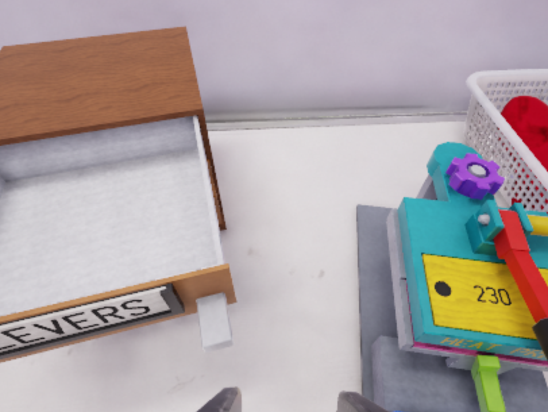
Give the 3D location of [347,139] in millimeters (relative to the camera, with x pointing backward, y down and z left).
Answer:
(-581, -121, -134)

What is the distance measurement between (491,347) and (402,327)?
0.062 metres

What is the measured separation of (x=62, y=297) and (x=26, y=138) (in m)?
0.142

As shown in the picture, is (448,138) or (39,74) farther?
(448,138)

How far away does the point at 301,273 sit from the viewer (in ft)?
1.389

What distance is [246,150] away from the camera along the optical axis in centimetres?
56.2

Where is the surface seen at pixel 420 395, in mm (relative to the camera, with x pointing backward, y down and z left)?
(-302, 170, -132)

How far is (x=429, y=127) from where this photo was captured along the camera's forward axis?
0.602 meters

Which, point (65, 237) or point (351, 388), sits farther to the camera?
point (351, 388)

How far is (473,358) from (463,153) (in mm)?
210

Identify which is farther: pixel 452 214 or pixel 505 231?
pixel 452 214

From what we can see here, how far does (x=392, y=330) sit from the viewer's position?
371 mm

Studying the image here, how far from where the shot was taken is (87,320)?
206mm

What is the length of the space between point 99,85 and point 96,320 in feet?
0.765

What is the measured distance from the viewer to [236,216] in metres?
0.477

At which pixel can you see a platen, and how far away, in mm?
[419, 345], 266 mm

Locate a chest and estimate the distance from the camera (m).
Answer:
(135, 189), 0.314 m

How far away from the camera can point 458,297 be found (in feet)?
0.856

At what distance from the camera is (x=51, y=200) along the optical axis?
1.002ft
